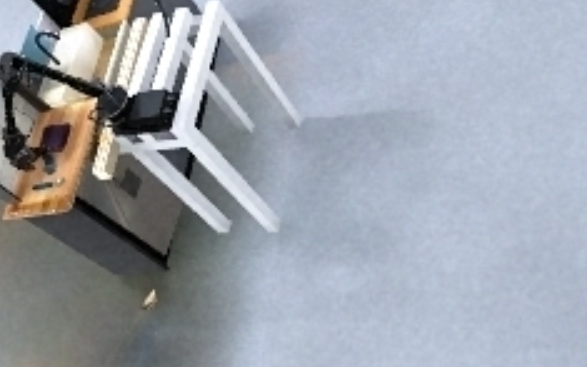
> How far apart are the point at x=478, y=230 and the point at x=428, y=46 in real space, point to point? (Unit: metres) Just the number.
0.72
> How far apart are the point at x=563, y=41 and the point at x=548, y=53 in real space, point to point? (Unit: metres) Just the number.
0.06
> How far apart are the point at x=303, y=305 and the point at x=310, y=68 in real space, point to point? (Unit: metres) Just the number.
0.92
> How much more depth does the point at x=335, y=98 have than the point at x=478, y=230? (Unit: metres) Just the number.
0.46
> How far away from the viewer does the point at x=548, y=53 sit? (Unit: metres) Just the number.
2.20
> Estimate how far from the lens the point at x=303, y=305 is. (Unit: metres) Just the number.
2.09
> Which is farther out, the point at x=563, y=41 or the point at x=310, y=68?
point at x=310, y=68
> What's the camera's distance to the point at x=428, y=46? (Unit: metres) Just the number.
2.41
